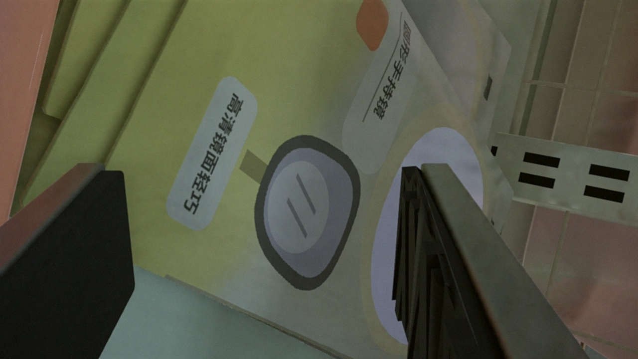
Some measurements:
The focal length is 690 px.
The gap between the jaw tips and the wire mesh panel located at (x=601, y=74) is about 31.6 cm.
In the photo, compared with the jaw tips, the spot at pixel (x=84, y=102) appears higher.
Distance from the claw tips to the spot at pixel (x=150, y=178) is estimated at 4.8 cm.
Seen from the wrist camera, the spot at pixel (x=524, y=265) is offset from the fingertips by 13.9 cm right.
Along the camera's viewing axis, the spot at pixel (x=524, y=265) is 43.7 cm out.
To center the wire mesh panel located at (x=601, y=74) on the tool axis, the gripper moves 15.9 cm right and 3.0 cm down.
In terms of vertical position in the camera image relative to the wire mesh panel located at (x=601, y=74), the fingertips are further down.
